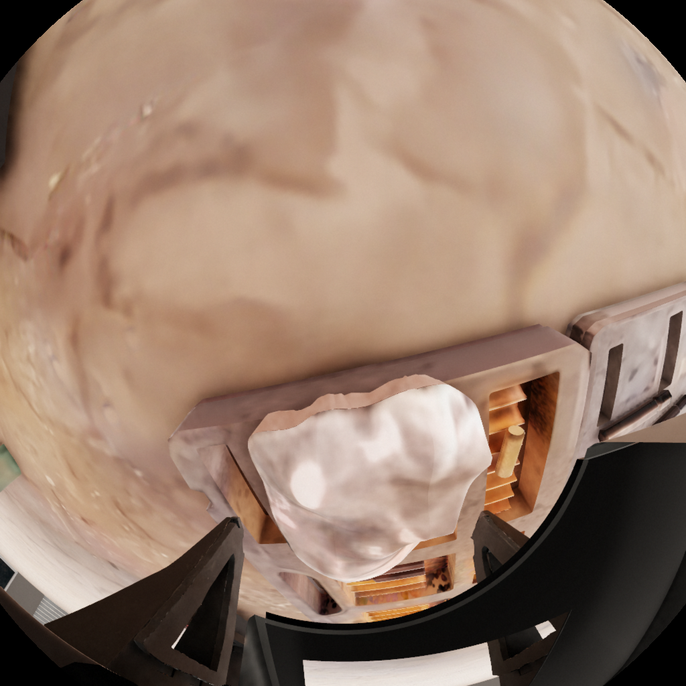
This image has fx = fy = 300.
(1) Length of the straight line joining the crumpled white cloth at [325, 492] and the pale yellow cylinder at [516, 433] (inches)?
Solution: About 3 inches
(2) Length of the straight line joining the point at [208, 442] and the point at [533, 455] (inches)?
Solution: About 6 inches
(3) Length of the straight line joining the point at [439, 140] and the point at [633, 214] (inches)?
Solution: About 5 inches
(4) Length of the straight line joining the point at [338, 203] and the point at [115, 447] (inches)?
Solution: About 8 inches
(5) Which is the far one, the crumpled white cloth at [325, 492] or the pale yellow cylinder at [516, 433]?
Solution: The pale yellow cylinder
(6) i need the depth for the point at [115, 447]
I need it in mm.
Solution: About 152 millimetres
